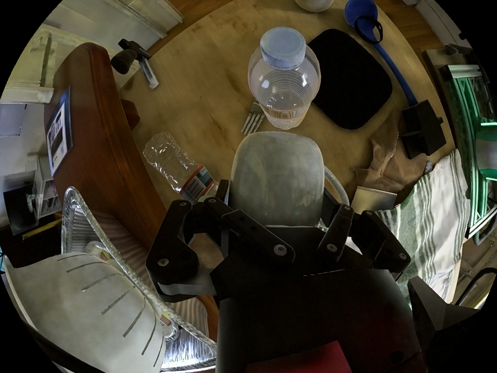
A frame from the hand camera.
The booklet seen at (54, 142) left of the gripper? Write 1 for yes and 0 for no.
1
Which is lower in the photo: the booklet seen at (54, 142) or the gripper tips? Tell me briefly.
The gripper tips are lower in the photo.
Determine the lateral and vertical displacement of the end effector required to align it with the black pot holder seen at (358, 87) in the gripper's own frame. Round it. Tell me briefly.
You'd move 16 cm to the right and 12 cm up.
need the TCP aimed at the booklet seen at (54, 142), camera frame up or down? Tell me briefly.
Head up to aim at the booklet seen at (54, 142).
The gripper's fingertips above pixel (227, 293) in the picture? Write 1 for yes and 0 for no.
1.
